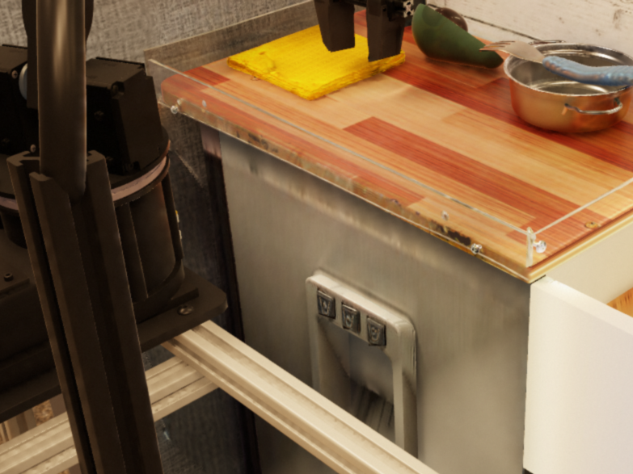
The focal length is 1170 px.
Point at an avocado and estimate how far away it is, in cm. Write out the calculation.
Pixel: (446, 34)
Edge pixels: (454, 62), (461, 16)
Span in the image = sqrt((461 - 454)^2 + (62 - 16)^2) = 47 px
Real span ≈ 3.7 cm
Distance = focal length * real span / span in the image = 1170 * 3.7 / 47 = 92.1 cm
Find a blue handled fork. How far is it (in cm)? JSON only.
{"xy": [622, 79], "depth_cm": 79.5}
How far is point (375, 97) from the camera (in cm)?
87.7
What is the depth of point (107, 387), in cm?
34.8
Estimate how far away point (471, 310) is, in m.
0.757
